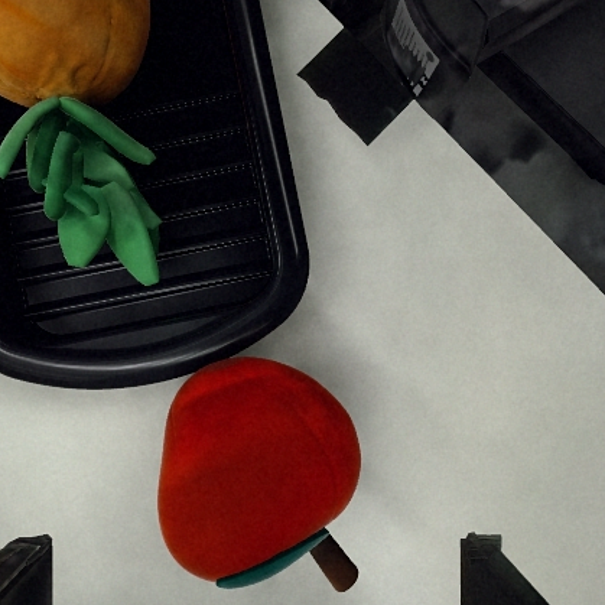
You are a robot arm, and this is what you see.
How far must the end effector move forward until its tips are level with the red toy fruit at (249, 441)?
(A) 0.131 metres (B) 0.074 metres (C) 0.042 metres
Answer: (C)
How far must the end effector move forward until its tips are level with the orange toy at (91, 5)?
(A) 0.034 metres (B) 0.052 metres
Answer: (B)
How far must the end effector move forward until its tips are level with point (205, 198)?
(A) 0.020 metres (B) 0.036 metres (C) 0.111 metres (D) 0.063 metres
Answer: (C)
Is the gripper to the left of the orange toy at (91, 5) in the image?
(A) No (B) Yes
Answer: (A)
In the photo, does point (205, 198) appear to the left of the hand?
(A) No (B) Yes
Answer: (B)
